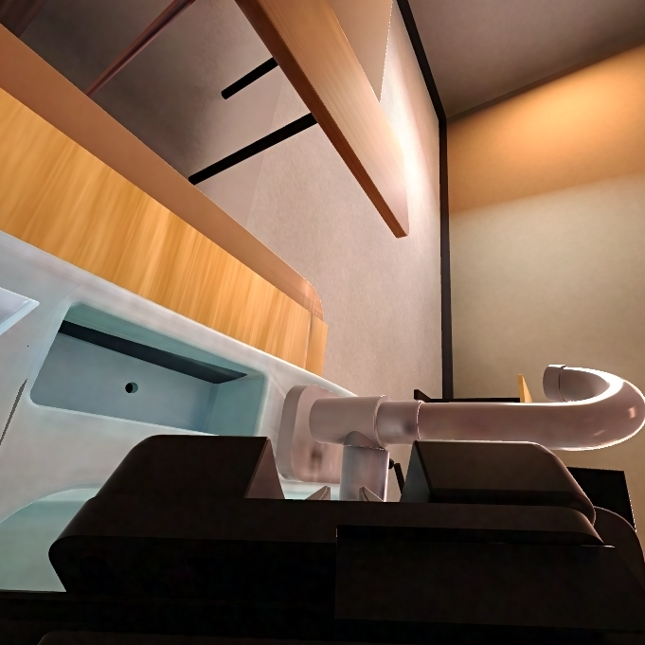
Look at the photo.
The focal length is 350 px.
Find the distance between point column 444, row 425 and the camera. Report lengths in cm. Depth: 15.7 centimeters.
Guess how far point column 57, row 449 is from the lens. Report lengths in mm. Maybe 108 millimeters.
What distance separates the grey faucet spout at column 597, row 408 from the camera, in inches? The camera is 5.2 inches from the grey faucet spout at column 597, row 408.
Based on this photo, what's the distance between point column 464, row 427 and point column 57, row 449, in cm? About 14.9 centimeters.
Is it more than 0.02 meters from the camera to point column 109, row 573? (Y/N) Y
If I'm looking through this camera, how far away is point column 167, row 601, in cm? It's about 3.7 centimeters away.
